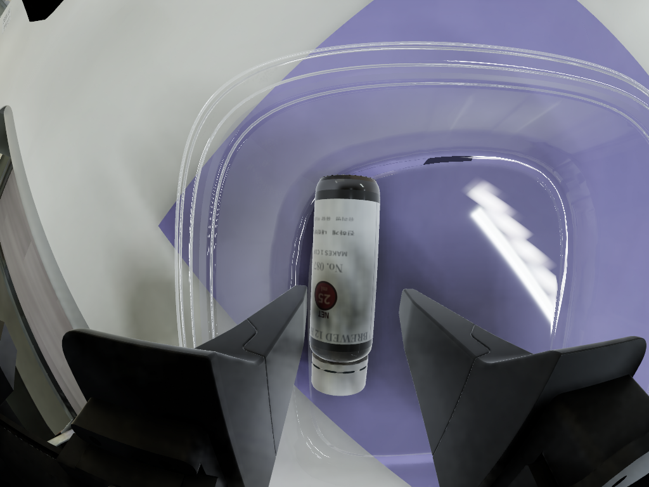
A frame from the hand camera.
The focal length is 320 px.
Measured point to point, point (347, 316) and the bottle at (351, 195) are 41 millimetres apart.
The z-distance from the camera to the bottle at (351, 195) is 104 millimetres.
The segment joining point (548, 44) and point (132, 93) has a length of 237 millimetres.
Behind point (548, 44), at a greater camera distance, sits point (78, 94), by 58 millimetres.
